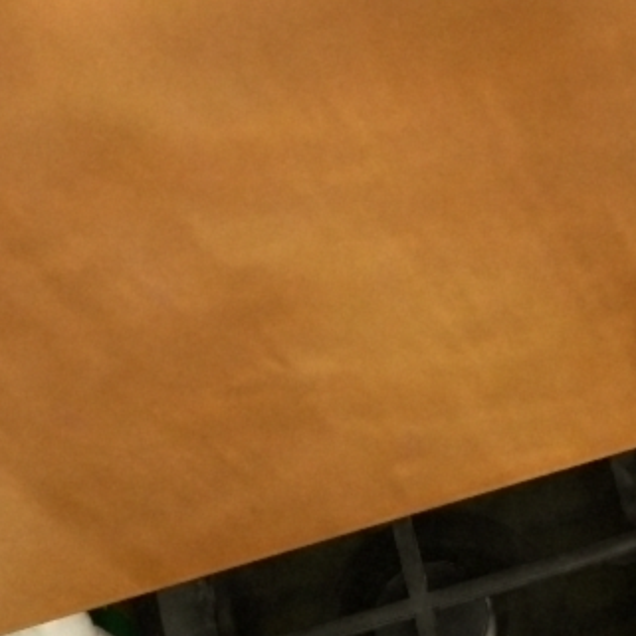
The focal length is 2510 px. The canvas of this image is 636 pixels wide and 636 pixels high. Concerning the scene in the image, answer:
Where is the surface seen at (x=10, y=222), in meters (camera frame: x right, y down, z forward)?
(-0.068, -0.021, 0.560)

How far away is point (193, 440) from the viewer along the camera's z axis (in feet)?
2.313

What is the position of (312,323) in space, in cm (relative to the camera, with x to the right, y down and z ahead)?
(-0.2, 0.2, 64.8)

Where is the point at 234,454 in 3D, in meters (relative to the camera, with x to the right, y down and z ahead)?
(-0.024, 0.039, 0.722)

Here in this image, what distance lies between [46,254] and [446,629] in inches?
27.22

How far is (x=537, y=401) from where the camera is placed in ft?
2.417

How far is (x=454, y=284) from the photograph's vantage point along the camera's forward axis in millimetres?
645

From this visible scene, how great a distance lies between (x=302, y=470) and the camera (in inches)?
29.39

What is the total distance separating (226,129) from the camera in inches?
21.36

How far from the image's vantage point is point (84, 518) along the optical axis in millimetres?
743

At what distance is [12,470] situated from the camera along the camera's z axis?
69.5cm

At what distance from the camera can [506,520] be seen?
129.1 cm

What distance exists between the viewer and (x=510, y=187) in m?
0.599
